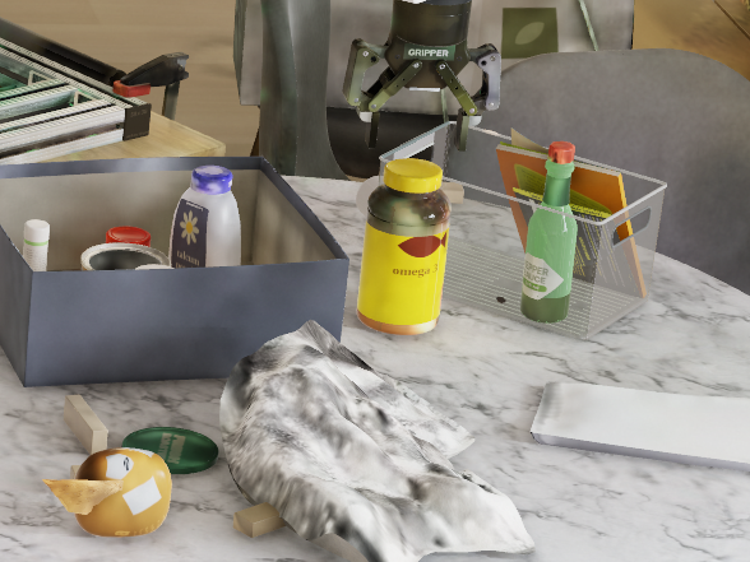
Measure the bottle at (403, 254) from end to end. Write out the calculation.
Actual size ≈ 14.2 cm
Edge pixels: (395, 334), (410, 192)
Apparent size = sqrt((410 - 395)^2 + (334 - 192)^2) = 143 px
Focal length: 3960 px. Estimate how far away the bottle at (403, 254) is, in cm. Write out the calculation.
Depth = focal length * actual size / apparent size = 3960 * 14.2 / 143 = 393.2 cm
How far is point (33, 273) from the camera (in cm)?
359.6
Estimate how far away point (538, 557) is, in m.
3.40
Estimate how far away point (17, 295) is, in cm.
364.7
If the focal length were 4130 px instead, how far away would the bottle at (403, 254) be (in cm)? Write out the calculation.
Depth = focal length * actual size / apparent size = 4130 * 14.2 / 143 = 410.1 cm
